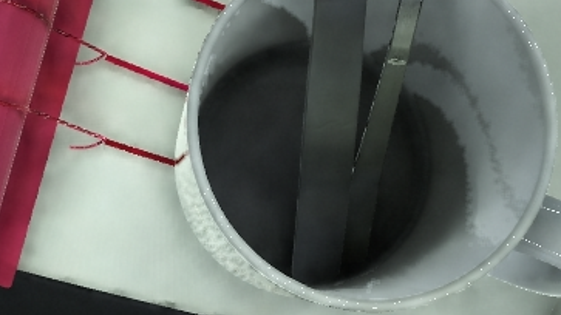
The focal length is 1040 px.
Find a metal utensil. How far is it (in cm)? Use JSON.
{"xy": [343, 19], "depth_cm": 25.4}
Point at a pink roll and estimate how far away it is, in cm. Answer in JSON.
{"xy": [2, 165], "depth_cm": 32.2}
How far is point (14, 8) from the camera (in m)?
0.32
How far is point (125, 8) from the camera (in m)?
0.34
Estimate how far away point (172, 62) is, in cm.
34.5
